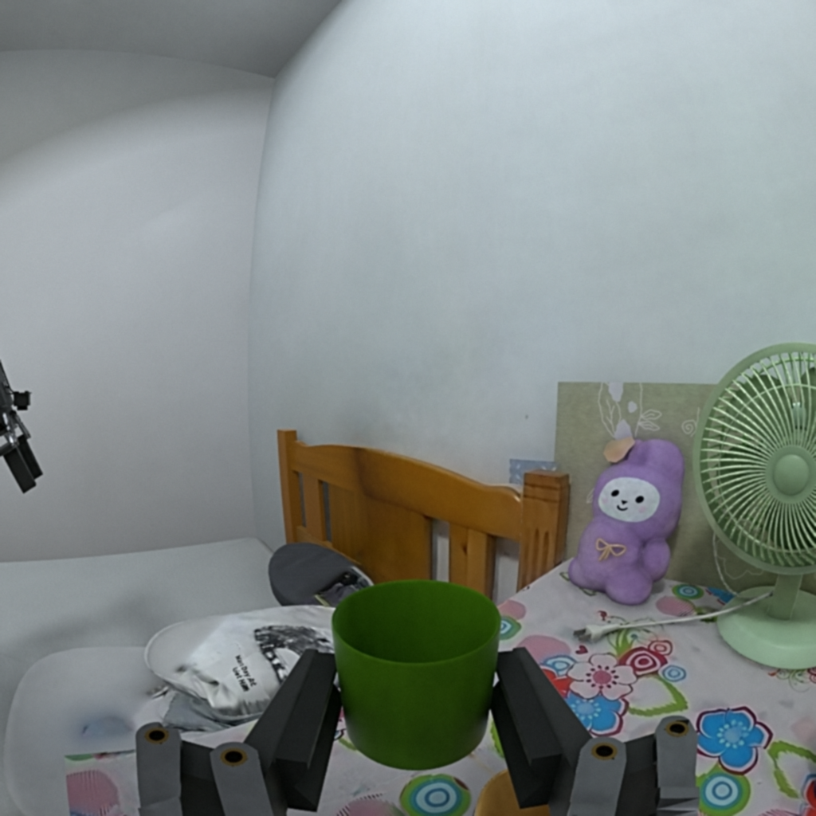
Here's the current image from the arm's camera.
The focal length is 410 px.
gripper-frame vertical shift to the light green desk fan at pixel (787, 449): 6 cm up
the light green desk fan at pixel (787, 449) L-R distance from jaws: 32 cm to the right
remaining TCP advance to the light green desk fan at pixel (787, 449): 11 cm
